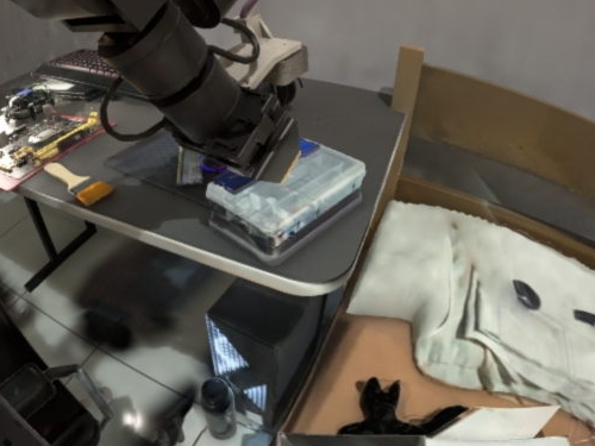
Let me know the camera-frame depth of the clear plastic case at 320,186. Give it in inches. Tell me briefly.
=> About 14.2 in.
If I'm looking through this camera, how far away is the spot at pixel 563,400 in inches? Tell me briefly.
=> I'd say 20.4 in.
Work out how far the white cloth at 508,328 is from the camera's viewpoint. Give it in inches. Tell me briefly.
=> Its depth is about 23.1 in.
